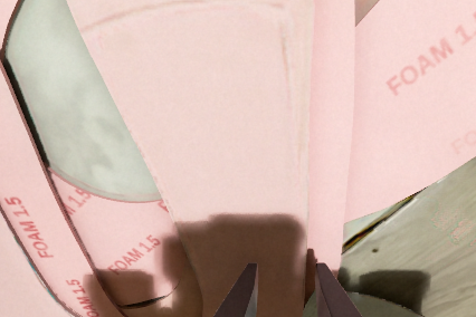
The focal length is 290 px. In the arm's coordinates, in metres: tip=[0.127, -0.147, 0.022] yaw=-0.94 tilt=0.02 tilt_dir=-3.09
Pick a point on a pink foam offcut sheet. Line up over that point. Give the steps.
Pink foam offcut sheet: pixel (38, 209)
Spot straight below the gripper: (286, 243)
Error right in the image ≈ -0.120 m
Error up in the image ≈ 0.017 m
Image right, in the arm's axes = (cos(yaw), sin(yaw)) = (cos(-0.94), sin(-0.94)) = (0.590, -0.808)
Image up, in the arm's axes = (-sin(yaw), cos(yaw)) = (0.808, 0.590)
Move = error right * image right + error up * image up = -0.120 * (0.590, -0.808) + 0.017 * (0.808, 0.590) = (-0.057, 0.107) m
New position = tip + move = (0.127, -0.147) + (-0.057, 0.107) = (0.070, -0.040) m
Length of the move = sqrt((-0.057)^2 + 0.107^2) = 0.121 m
Lined up before moving (within 0.02 m)? 0.121 >= 0.02, so no
